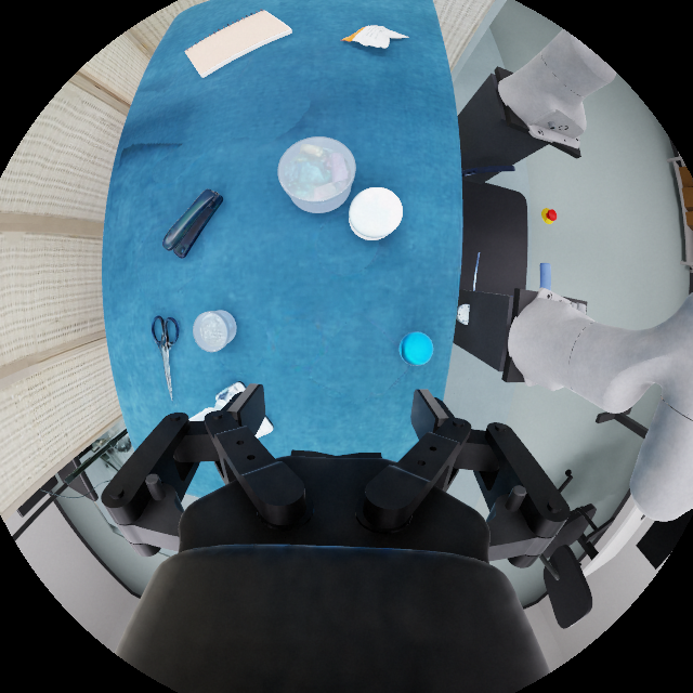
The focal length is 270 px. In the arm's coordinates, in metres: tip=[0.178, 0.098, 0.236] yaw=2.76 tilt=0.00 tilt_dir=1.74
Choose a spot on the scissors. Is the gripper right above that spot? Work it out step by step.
Scissors: pixel (168, 378)
Spot straight below the gripper: (341, 324)
Error right in the picture ≈ -0.324 m
Error up in the picture ≈ -0.107 m
Picture right, in the arm's axes = (cos(yaw), sin(yaw)) = (cos(2.76), sin(2.76)) = (-0.928, 0.372)
Picture up, in the arm's axes = (-sin(yaw), cos(yaw)) = (-0.372, -0.928)
Move = error right × picture right + error up × picture up = -0.324 × (-0.928, 0.372) + (-0.107) × (-0.372, -0.928) = (0.340, -0.021) m
New position = tip + move = (0.178, 0.098) + (0.340, -0.021) = (0.518, 0.077) m
Length of the move = √(0.340² + (-0.021)²) = 0.341 m
Lined up (within 0.02 m)? 0.341 ≥ 0.02, so no
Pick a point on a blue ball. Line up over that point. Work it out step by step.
Blue ball: pixel (413, 345)
Spot straight below the gripper: (341, 324)
Error right in the picture ≈ 0.103 m
Error up in the picture ≈ -0.019 m
Picture right, in the arm's axes = (cos(yaw), sin(yaw)) = (cos(2.76), sin(2.76)) = (-0.928, 0.372)
Picture up, in the arm's axes = (-sin(yaw), cos(yaw)) = (-0.372, -0.928)
Move = error right × picture right + error up × picture up = 0.103 × (-0.928, 0.372) + (-0.019) × (-0.372, -0.928) = (-0.089, 0.056) m
New position = tip + move = (0.178, 0.098) + (-0.089, 0.056) = (0.089, 0.154) m
Length of the move = √((-0.089)² + 0.056²) = 0.105 m
Lined up to begin with (within 0.02 m)? 0.105 ≥ 0.02, so no
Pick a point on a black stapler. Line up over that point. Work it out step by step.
Black stapler: pixel (198, 214)
Spot straight below the gripper: (341, 324)
Error right in the picture ≈ -0.225 m
Error up in the picture ≈ 0.172 m
Picture right, in the arm's axes = (cos(yaw), sin(yaw)) = (cos(2.76), sin(2.76)) = (-0.928, 0.372)
Picture up, in the arm's axes = (-sin(yaw), cos(yaw)) = (-0.372, -0.928)
Move = error right × picture right + error up × picture up = -0.225 × (-0.928, 0.372) + 0.172 × (-0.372, -0.928) = (0.145, -0.243) m
New position = tip + move = (0.178, 0.098) + (0.145, -0.243) = (0.323, -0.145) m
Length of the move = √(0.145² + (-0.243)²) = 0.283 m
Lined up to begin with (within 0.02 m)? 0.283 ≥ 0.02, so no
